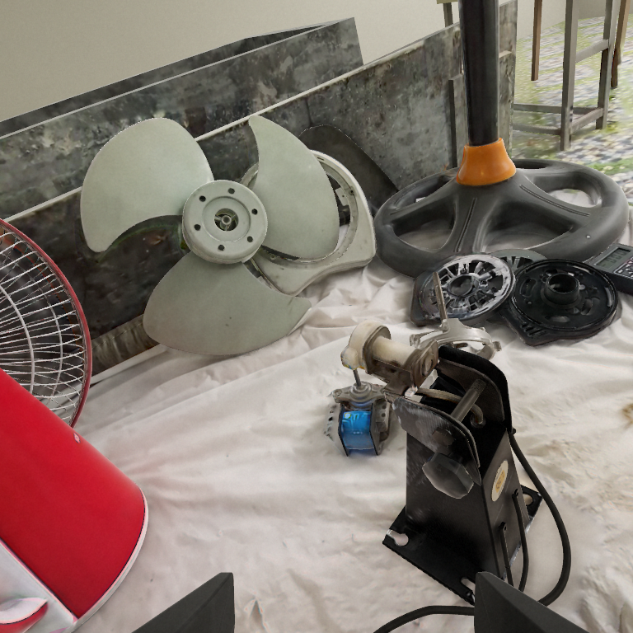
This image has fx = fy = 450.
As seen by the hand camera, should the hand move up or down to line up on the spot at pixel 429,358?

up

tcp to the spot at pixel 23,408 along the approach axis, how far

0.257 metres

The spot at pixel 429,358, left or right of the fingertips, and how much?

right: 0.053 metres

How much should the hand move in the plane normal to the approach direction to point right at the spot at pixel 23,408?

left: 0.254 metres, down: 0.041 metres

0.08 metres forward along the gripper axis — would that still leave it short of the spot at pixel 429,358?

yes

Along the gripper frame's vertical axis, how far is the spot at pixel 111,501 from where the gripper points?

down: 0.142 metres

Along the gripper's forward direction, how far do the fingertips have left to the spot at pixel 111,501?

0.301 metres

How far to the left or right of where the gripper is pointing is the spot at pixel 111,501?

left: 0.212 metres

